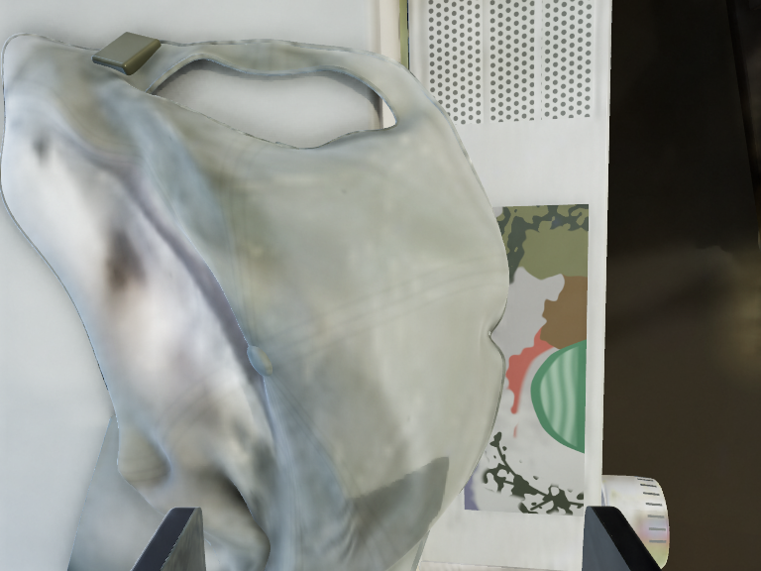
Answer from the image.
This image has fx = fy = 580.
Would moving the gripper 6 inches in its pointing direction leave it still before pixel (120, 365)?
Answer:
nope
Would moving the gripper 1.1 inches in its pointing direction leave it still before pixel (398, 408)?
Answer:
nope
Would moving the gripper 20 inches in its pointing direction leave it still before pixel (590, 428)?
Answer:
nope
Would moving the gripper 1.1 inches in its pointing direction leave it still before the grey cap at (310, 306)?
Answer:
nope
Am I to the right of the grey cap at (310, 306), meaning I should slide left?
Answer:
yep
Operator check: pixel (120, 365) left or right of TCP?
Answer:
left
